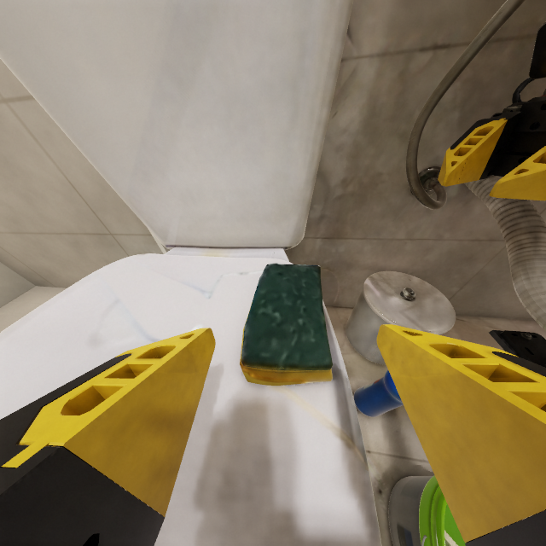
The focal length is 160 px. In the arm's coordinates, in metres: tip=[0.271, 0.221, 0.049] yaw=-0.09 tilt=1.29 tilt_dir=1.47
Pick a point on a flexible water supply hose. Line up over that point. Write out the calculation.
Flexible water supply hose: at (474, 46)
Where the gripper would land: (291, 359)
Error right in the picture ≈ 0.218 m
Error up in the picture ≈ 0.271 m
Picture right, in the arm's axes = (cos(yaw), sin(yaw)) = (cos(-0.09), sin(-0.09)) = (0.996, -0.090)
Picture up, in the arm's axes = (-sin(yaw), cos(yaw)) = (0.090, 0.996)
Move = error right · picture right + error up · picture up = 0.218 · (0.996, -0.090) + 0.271 · (0.090, 0.996) = (0.242, 0.250) m
Target = tip + move = (0.271, 0.221) + (0.242, 0.250) = (0.513, 0.471) m
Distance to move = √(0.242² + 0.250²) = 0.348 m
Lined up already (within 0.02 m)? 0.348 ≥ 0.02, so no
